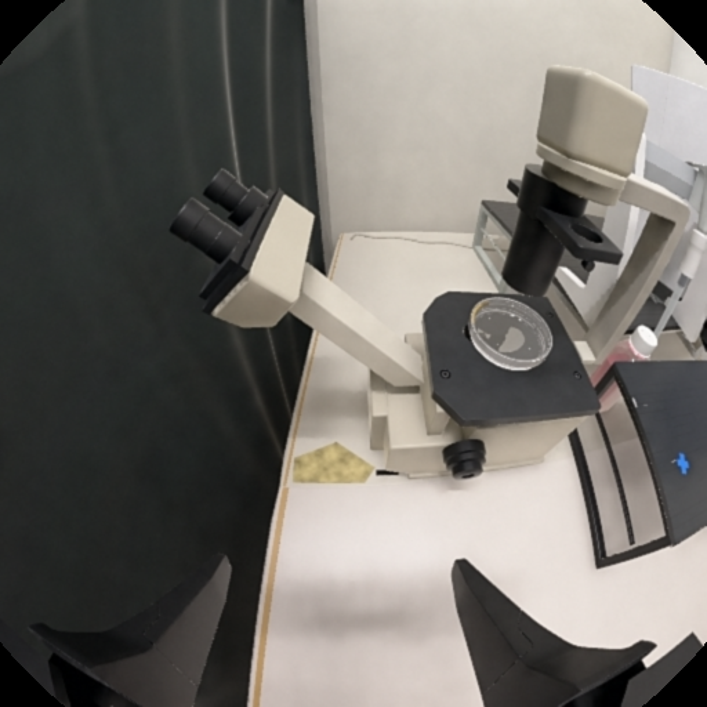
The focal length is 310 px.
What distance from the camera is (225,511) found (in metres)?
0.443

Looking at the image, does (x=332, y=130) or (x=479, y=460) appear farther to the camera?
(x=332, y=130)

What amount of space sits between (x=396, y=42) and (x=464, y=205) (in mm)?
448

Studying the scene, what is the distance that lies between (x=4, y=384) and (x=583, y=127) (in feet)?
1.250

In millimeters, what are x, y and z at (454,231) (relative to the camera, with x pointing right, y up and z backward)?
(279, 336, -790)

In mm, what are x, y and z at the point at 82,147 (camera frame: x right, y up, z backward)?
(-202, 154, -134)

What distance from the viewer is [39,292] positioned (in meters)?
0.136

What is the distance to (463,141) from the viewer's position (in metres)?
0.594

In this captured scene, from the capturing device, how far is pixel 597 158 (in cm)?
12.5

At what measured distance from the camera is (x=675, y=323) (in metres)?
0.345

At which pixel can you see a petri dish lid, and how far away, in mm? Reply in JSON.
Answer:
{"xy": [526, 334], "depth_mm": 287}

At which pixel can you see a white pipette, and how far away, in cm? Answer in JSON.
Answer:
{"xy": [693, 261], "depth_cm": 22.3}

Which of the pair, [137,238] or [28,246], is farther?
[137,238]

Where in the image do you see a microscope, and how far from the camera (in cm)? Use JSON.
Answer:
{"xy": [434, 394], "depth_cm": 27.2}

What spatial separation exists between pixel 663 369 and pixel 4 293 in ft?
2.230

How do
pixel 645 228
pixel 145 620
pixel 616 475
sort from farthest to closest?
pixel 616 475
pixel 645 228
pixel 145 620

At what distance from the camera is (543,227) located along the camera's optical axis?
18.6cm

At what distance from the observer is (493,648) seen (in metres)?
0.057

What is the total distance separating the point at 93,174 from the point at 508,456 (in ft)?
1.686

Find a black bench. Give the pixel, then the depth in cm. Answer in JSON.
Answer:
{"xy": [663, 420], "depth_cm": 24.0}

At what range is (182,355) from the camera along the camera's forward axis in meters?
0.325
